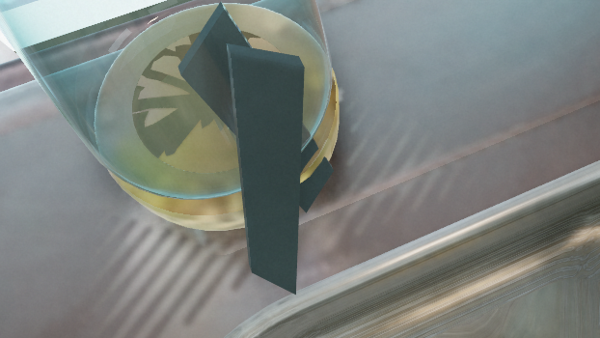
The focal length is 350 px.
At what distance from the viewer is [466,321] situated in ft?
0.88

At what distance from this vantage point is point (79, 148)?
128mm

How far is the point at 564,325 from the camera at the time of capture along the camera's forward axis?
264 mm

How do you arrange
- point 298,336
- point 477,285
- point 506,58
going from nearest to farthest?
point 506,58 < point 298,336 < point 477,285

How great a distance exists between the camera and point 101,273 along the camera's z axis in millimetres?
111

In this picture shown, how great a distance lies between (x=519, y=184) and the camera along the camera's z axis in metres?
0.11

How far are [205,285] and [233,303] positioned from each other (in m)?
0.01

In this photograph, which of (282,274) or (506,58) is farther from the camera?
(506,58)

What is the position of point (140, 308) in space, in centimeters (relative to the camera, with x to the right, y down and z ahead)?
(-4.9, 4.3, 10.6)

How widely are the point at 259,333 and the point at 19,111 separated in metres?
0.12

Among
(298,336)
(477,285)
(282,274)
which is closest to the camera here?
(282,274)

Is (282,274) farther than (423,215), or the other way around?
(423,215)

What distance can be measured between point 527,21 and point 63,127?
7.21 inches

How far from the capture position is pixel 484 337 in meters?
0.26

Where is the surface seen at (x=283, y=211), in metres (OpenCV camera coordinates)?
(-0.003, 0.008, 0.063)

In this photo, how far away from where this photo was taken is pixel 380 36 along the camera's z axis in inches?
5.45

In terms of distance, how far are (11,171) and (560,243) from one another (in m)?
0.35

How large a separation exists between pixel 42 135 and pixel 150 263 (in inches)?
2.67

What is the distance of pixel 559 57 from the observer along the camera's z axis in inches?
5.13

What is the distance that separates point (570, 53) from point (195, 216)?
0.14 metres

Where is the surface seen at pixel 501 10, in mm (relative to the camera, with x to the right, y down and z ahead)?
(80, -63, 140)

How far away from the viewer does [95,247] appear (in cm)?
11.4

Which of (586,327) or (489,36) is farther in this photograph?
(586,327)
